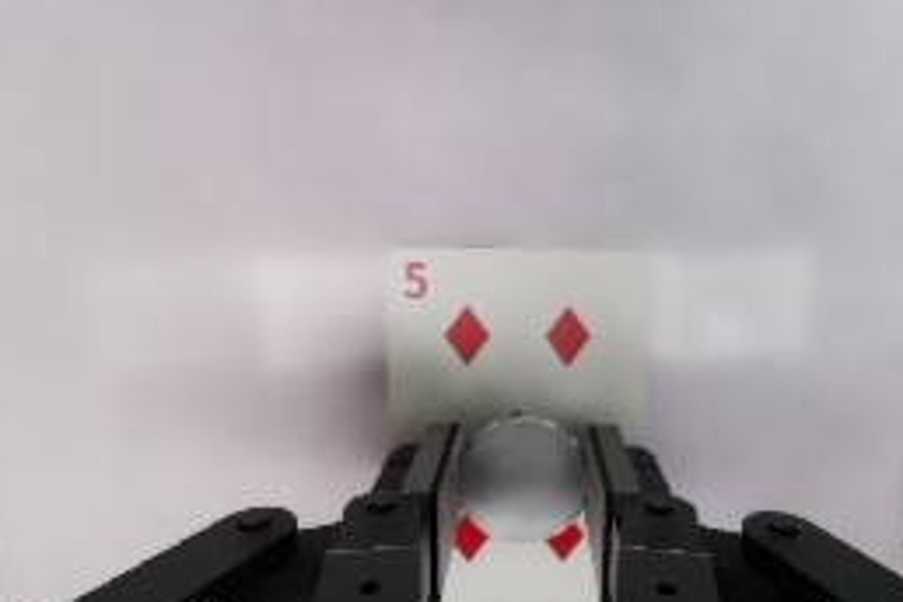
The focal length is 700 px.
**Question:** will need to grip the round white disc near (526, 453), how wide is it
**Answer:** approx. 0.028 m

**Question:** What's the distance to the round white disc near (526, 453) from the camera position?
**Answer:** approx. 0.148 m

